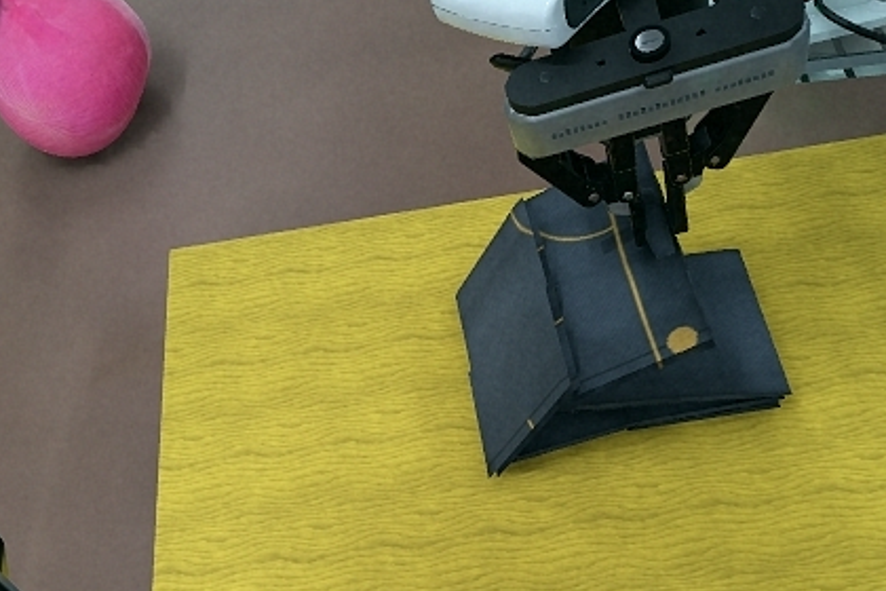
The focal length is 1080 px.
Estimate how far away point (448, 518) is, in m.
0.638
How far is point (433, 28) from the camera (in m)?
1.099
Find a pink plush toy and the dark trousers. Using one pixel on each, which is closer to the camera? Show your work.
Pink plush toy: at (70, 45), depth ≈ 96.5 cm
Dark trousers: at (570, 275), depth ≈ 63.8 cm
Depths: 63.8 < 96.5
Answer: dark trousers
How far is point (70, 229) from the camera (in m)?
0.985
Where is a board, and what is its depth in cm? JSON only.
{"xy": [636, 539], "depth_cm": 61.4}
